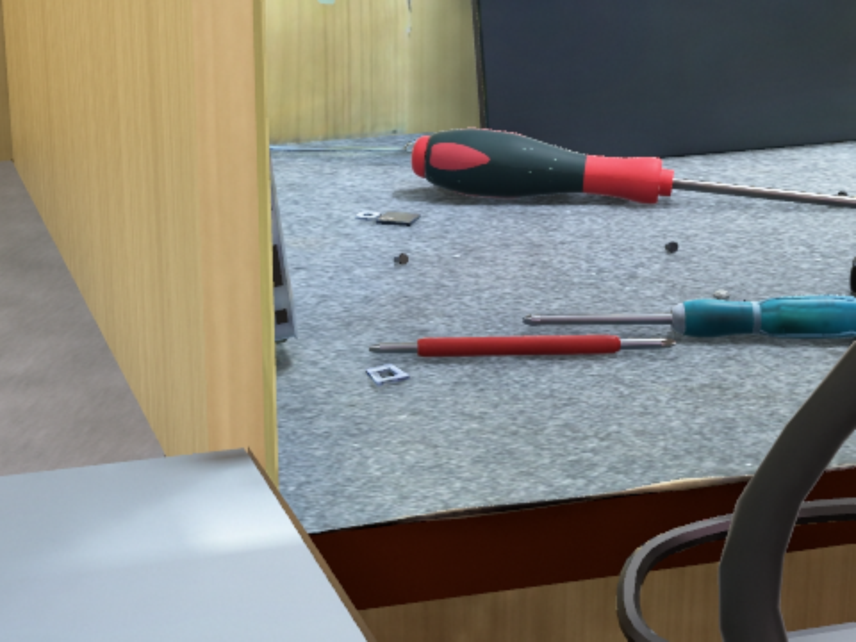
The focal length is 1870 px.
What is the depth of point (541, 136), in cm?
87.7
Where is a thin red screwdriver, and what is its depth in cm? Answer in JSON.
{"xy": [591, 341], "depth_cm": 62.6}
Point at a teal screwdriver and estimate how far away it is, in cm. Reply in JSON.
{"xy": [815, 316], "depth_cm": 63.4}
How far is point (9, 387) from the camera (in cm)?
61.1
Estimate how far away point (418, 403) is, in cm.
58.9
